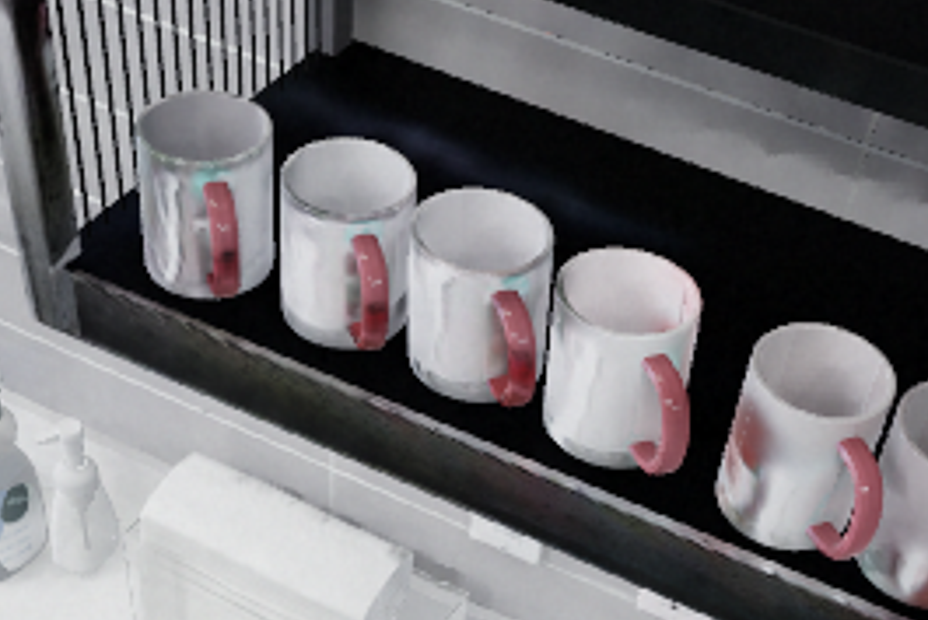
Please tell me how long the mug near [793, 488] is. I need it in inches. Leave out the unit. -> 4.6
